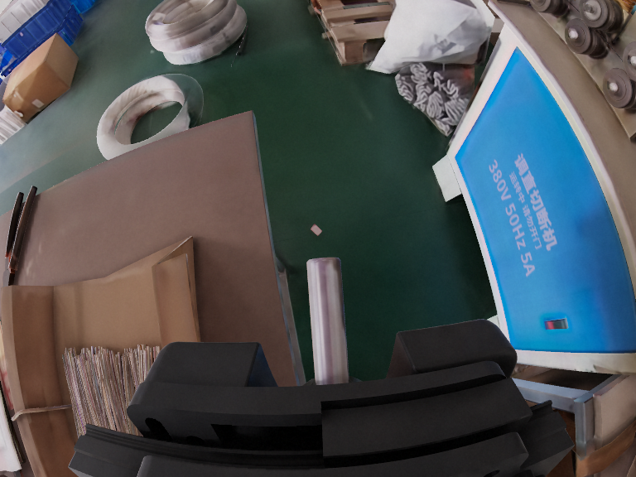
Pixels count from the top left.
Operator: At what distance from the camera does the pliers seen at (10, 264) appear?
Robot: 280 mm
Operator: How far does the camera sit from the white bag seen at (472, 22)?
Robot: 704 mm
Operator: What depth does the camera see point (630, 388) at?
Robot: 281 mm
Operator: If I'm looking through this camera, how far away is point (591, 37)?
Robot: 279 mm
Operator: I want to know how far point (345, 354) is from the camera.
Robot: 135 mm
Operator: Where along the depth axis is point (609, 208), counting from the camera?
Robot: 329 mm
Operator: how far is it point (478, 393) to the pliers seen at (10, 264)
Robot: 521 mm
